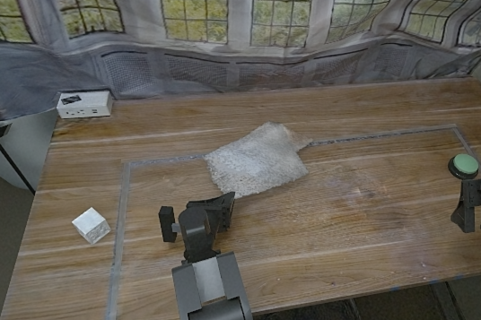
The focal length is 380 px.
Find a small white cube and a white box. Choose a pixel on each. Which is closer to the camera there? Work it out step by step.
Small white cube: at (87, 229), depth ~ 87.9 cm
White box: at (83, 109), depth ~ 115.1 cm
Comparison: 87.9 < 115.1
Answer: small white cube
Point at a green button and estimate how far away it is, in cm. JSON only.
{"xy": [465, 165], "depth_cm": 112.3}
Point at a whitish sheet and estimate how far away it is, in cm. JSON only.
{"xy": [253, 154], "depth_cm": 106.0}
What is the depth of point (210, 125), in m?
1.198
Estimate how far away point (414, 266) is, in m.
0.943
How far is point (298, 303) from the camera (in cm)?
86.1
